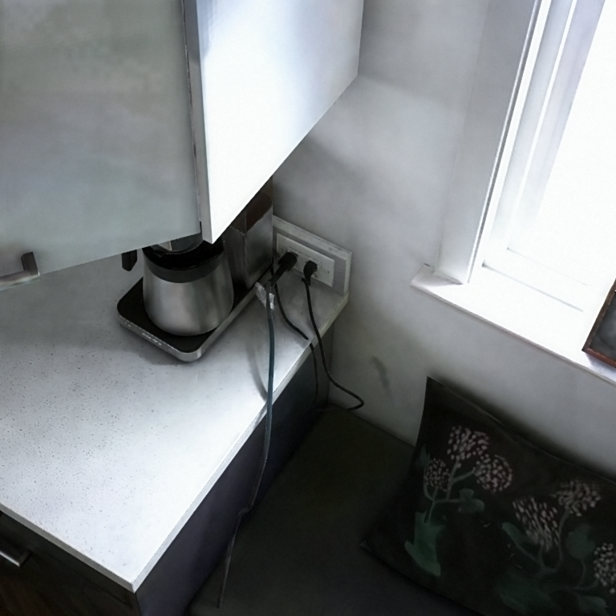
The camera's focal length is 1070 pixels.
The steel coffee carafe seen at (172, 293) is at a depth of 1.73 m.
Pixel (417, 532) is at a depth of 1.96 m.
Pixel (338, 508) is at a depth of 2.10 m.
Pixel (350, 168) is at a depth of 1.69 m.
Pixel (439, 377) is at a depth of 1.98 m.
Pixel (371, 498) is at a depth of 2.12 m.
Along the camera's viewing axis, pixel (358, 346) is 2.05 m out.
